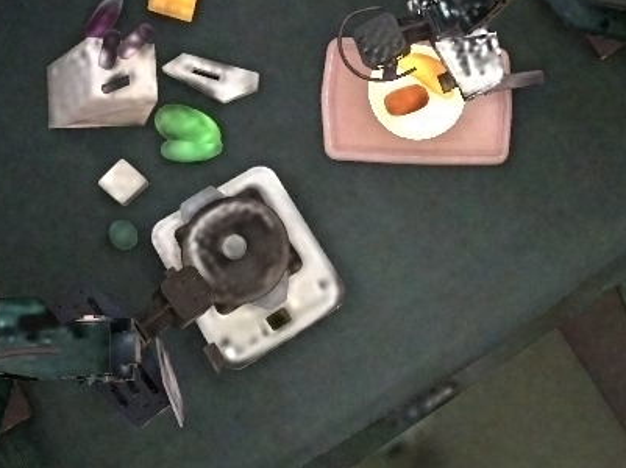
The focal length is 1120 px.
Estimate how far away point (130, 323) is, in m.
1.030
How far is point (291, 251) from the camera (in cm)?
124.3
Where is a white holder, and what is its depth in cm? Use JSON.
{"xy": [100, 105], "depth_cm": 124.3}
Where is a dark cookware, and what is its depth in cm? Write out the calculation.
Location: (236, 244)
Edge pixels: (203, 210), (272, 286)
Span in pixels = √((272 − 203)² + (286 − 210)²) = 103 px
Physical span ≈ 11.1 cm
Depth = focal length × physical span / span in pixels = 1120 × 11.1 / 103 = 120.7 cm
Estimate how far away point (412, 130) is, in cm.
132.0
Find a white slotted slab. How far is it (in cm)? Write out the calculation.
Location: (227, 89)
Edge pixels: (162, 66), (255, 91)
Span in pixels = √((255 − 162)² + (91 − 66)²) = 96 px
Physical span ≈ 11.4 cm
Depth = focal length × physical span / span in pixels = 1120 × 11.4 / 96 = 133.0 cm
